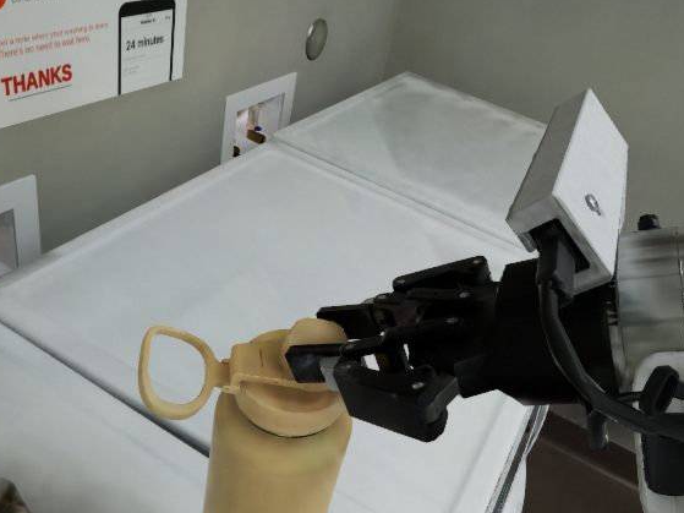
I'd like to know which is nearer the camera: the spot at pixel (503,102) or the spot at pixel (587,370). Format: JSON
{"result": "spot at pixel (587,370)"}
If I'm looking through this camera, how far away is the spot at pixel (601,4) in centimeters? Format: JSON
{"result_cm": 167}
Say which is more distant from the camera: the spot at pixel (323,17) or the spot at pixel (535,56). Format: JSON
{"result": "spot at pixel (535,56)"}
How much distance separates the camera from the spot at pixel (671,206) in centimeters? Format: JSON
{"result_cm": 180}
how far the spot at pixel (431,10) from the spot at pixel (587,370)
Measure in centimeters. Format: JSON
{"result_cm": 178}
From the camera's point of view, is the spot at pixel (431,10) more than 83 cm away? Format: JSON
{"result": true}
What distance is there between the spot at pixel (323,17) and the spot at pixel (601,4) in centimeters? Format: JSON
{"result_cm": 73}
